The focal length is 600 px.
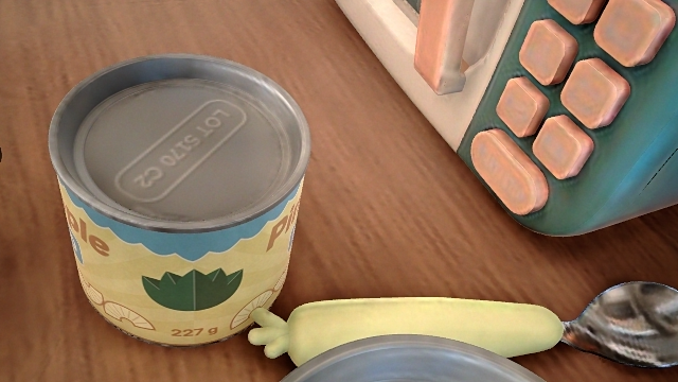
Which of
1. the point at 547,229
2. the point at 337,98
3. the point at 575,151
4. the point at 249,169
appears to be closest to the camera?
the point at 249,169

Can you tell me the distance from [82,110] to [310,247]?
0.09 metres

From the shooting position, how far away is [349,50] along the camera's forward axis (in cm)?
29.3

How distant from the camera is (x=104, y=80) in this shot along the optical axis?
166 millimetres

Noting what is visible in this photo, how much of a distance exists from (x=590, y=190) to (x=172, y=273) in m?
0.13

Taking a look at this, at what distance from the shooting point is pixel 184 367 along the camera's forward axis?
0.17m

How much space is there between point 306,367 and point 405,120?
18.8 cm

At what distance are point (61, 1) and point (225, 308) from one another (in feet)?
0.64

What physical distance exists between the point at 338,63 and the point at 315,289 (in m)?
0.13

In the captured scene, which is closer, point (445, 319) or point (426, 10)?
point (445, 319)

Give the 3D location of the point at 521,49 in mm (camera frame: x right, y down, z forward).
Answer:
(60, -46, 196)

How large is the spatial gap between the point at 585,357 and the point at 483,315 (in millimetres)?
43

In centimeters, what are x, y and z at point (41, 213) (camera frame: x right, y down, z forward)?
(-9.9, 0.8, 19.8)

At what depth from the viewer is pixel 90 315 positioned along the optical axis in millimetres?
177

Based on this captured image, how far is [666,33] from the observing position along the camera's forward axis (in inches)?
6.09

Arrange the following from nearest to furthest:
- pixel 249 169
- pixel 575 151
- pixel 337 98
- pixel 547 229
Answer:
pixel 249 169 → pixel 575 151 → pixel 547 229 → pixel 337 98

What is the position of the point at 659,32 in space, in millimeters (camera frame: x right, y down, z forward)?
(82, -41, 153)

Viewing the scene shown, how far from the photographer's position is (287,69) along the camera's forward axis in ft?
0.90

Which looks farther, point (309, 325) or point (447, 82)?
point (447, 82)

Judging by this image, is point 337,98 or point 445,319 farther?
point 337,98

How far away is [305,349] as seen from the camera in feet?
0.55

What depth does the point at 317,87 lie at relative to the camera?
0.883 feet

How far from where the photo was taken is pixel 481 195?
24.0 cm
